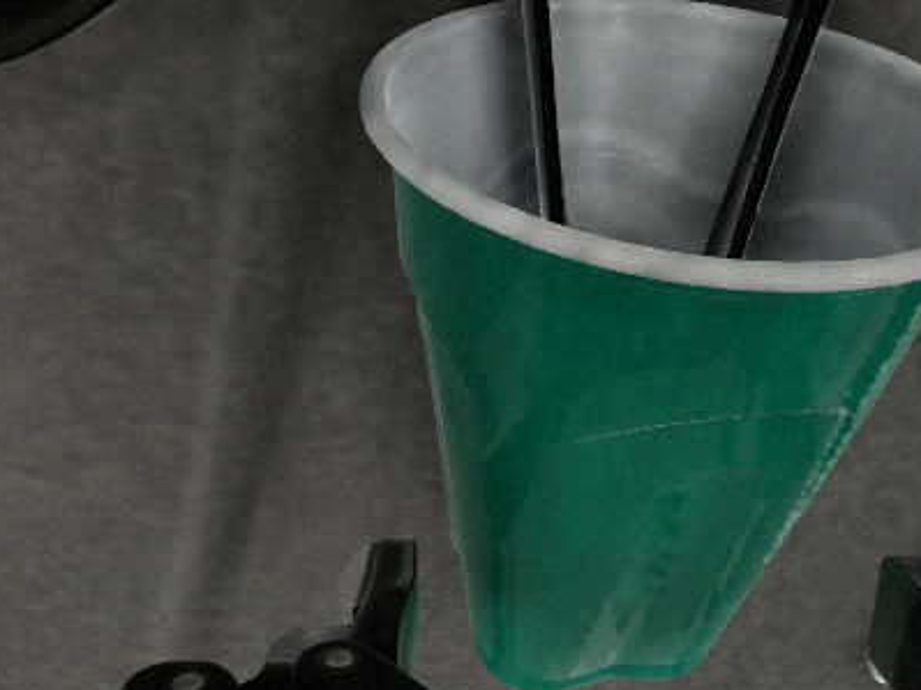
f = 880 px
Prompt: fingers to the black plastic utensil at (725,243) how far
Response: Roughly 2.7 inches

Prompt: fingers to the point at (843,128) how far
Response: Roughly 3.6 inches

